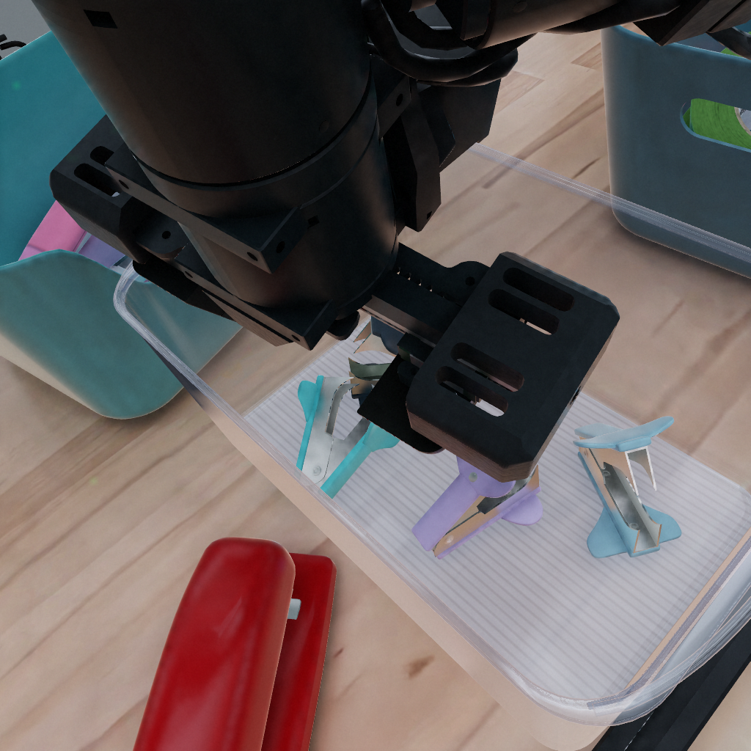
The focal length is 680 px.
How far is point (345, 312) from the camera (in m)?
0.193
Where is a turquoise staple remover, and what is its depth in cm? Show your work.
Pixel: (338, 455)
Edges: (297, 389), (361, 464)
Span in the image = sqrt((361 - 297)^2 + (464 - 389)^2) = 99 px
Real span ≈ 4.4 cm
Depth = focal length * real span / span in the image = 680 * 4.4 / 99 = 30.2 cm
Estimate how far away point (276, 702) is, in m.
0.244
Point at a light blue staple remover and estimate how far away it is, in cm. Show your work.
Pixel: (612, 447)
Edges: (623, 429), (635, 557)
Span in the image = sqrt((635 - 623)^2 + (557 - 429)^2) = 129 px
Real span ≈ 5.0 cm
Depth = focal length * real span / span in the image = 680 * 5.0 / 129 = 26.4 cm
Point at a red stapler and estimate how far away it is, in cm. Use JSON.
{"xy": [241, 619], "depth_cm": 21.5}
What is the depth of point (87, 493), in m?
0.333
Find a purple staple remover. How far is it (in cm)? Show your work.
Pixel: (455, 521)
Edges: (421, 517), (538, 473)
Span in the image = sqrt((538 - 421)^2 + (517 - 473)^2) = 125 px
Real span ≈ 5.1 cm
Depth = focal length * real span / span in the image = 680 * 5.1 / 125 = 27.7 cm
